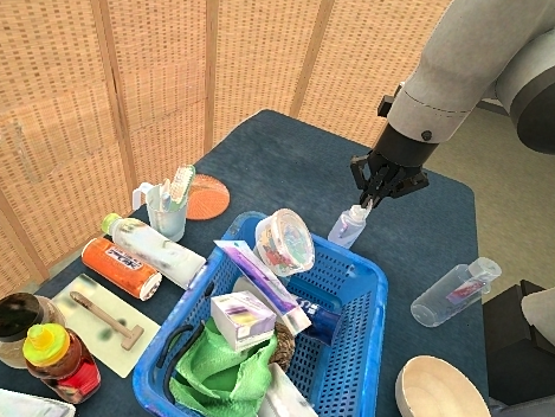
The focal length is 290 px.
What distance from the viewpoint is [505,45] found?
347 mm

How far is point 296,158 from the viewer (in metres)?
0.90

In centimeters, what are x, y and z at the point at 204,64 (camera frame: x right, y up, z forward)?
(-35.9, 66.6, 130.0)

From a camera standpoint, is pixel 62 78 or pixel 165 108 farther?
pixel 165 108

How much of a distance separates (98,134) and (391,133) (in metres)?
1.03

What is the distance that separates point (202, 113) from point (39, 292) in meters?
1.23

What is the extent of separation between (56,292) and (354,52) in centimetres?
152.6

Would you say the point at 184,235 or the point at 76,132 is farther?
the point at 76,132

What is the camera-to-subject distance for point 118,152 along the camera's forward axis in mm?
1136

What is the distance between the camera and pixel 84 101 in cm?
89.8

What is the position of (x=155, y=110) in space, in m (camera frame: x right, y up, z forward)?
(-0.555, 0.435, 1.201)

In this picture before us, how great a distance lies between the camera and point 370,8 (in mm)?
1342

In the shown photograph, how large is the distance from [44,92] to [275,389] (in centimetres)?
100.7

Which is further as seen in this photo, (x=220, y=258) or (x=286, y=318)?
(x=220, y=258)

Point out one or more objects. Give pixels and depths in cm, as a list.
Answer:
- clear bottle [434, 302]: 55.2 cm
- white container [290, 412]: 34.6 cm
- blue basket [366, 277]: 52.5 cm
- green towel [239, 386]: 32.7 cm

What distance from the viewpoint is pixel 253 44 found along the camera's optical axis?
134.7 cm

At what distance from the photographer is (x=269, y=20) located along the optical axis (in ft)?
4.27

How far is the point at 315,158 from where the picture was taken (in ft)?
3.02
